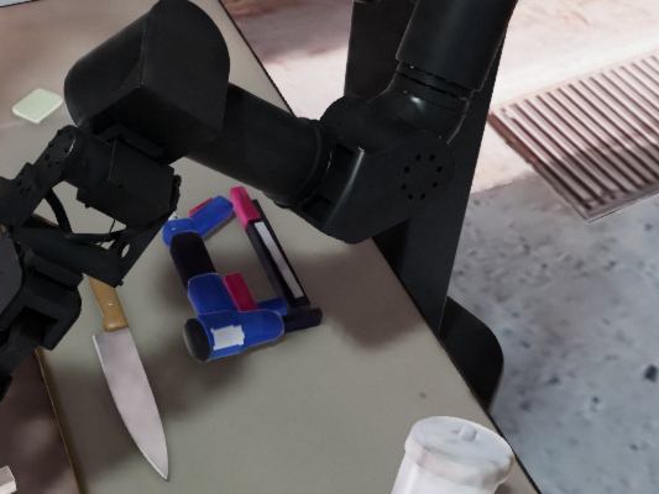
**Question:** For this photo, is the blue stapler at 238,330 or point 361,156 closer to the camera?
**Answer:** point 361,156

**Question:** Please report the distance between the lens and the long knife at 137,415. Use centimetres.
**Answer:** ~112.2 centimetres

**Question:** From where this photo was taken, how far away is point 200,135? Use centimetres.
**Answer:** ~83.9 centimetres

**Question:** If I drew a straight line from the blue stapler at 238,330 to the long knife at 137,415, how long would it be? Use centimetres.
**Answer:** ~13.2 centimetres

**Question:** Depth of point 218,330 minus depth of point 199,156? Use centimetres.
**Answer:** ~23.4 centimetres

